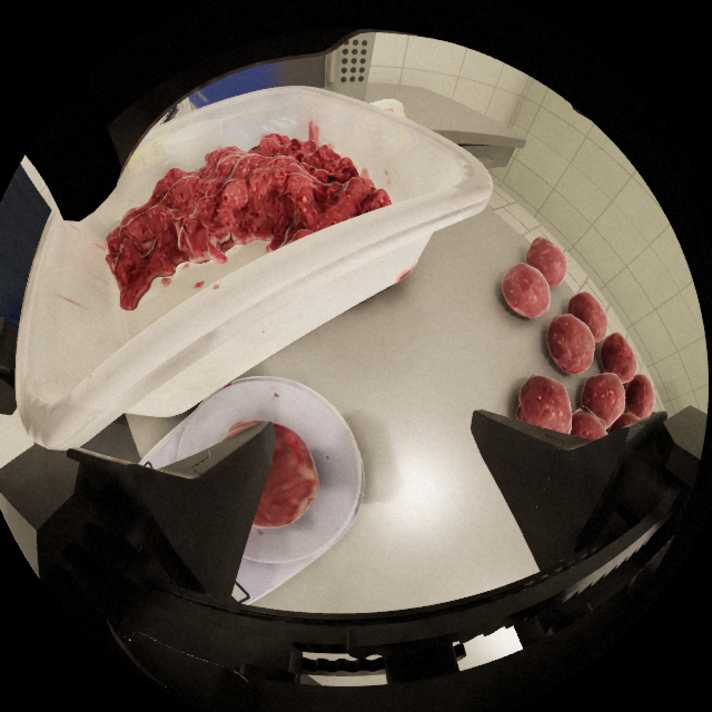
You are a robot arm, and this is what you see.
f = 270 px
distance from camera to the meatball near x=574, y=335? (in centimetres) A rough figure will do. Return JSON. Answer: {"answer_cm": 23}
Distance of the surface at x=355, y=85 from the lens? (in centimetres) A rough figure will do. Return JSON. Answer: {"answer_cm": 44}
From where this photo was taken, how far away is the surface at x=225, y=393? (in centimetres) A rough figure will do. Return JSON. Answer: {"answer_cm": 18}
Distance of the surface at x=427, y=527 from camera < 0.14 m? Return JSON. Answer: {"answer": false}
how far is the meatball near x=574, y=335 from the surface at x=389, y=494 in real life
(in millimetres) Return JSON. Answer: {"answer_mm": 259}
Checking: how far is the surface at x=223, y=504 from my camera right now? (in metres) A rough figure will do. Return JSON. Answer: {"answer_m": 0.06}
